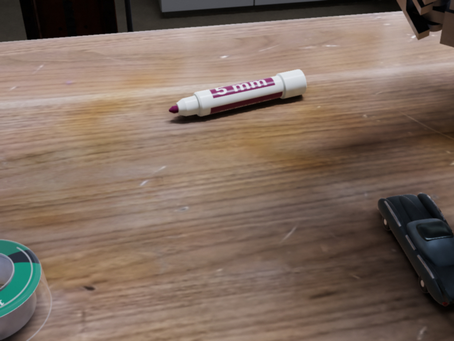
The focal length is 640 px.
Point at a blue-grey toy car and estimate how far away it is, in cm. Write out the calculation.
Position in the image: (430, 226)
Edges: (407, 256), (451, 230)
Span in the image = sqrt((451 - 407)^2 + (256 - 230)^2) = 51 px
Real span ≈ 2.6 cm
Depth = focal length * real span / span in the image = 640 * 2.6 / 51 = 32.6 cm
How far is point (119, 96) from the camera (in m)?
0.477
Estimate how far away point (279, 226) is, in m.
0.358
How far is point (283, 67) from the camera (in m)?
0.513
